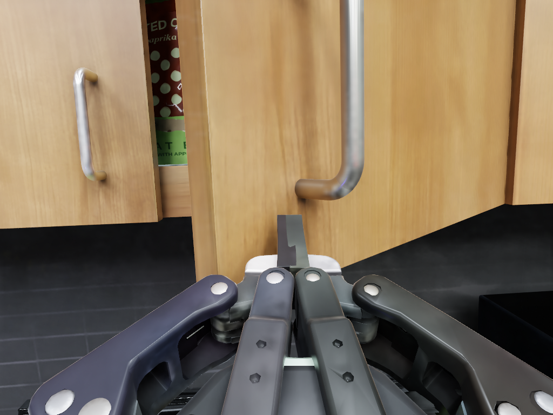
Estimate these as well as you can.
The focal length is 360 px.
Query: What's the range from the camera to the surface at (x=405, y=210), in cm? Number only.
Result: 24.8
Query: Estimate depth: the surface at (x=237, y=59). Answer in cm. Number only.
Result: 14.3
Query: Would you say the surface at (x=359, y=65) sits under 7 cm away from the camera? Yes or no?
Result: No.
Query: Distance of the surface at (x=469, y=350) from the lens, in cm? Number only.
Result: 9.1
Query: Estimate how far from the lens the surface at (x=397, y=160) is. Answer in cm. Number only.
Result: 23.4
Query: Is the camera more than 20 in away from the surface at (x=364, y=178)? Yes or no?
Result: No.
